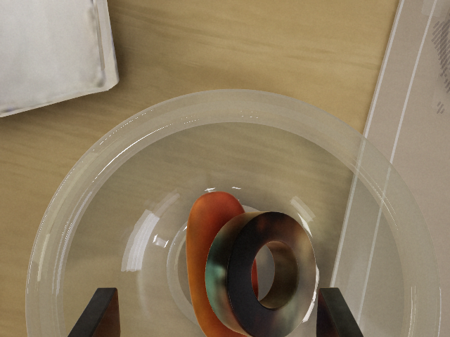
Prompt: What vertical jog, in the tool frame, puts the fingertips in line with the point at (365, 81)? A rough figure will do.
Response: The up/down offset of the point at (365, 81) from the tool axis, in the gripper frame, is 8 centimeters up.

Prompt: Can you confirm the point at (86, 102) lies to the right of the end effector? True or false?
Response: false

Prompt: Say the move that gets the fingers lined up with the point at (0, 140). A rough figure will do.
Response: That's 14 centimeters to the left and 5 centimeters up.

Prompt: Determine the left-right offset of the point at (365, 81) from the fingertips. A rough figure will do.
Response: Around 10 centimeters to the right.

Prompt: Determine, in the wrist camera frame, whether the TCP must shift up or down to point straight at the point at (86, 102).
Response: Up from the camera's view.

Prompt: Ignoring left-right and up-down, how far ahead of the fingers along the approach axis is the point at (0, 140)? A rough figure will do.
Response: Close to 11 centimeters.

